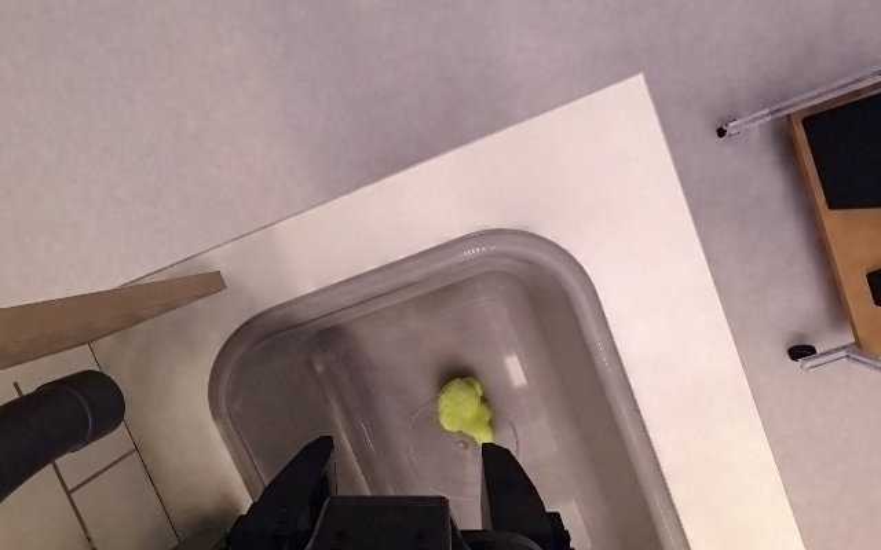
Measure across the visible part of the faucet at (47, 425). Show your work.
Real size ≈ 1.9 cm
Edge pixels: (27, 393), (65, 454)
Apparent size = sqrt((65 - 27)^2 + (454 - 393)^2) = 72 px
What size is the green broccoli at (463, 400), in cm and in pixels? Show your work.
Real size ≈ 3.1 cm
Edge pixels: (461, 379), (467, 434)
Apparent size = sqrt((467 - 461)^2 + (434 - 379)^2) = 55 px
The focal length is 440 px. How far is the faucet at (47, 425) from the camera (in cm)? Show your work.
Depth = focal length * real size / apparent size = 440 * 1.9 / 72 = 11.6 cm
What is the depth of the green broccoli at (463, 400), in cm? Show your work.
Depth = focal length * real size / apparent size = 440 * 3.1 / 55 = 24.8 cm
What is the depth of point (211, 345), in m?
0.203
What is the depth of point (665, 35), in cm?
79.4
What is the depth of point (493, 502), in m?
0.126
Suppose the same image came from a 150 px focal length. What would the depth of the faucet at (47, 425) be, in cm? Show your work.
Depth = focal length * real size / apparent size = 150 * 1.9 / 72 = 4.0 cm
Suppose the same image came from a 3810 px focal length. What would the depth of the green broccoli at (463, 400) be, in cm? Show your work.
Depth = focal length * real size / apparent size = 3810 * 3.1 / 55 = 214.7 cm
